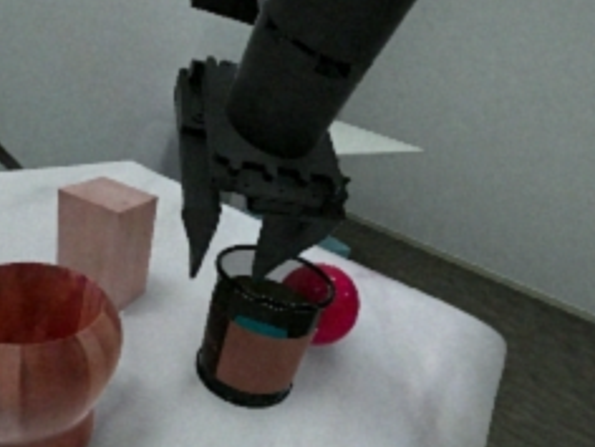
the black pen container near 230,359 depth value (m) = 0.276
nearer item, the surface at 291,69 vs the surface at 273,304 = surface at 291,69
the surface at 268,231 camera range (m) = 0.286
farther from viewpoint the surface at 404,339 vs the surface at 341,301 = surface at 404,339
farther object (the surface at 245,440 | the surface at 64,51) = surface at 64,51
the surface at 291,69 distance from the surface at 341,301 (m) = 0.224
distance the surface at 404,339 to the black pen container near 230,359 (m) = 0.253
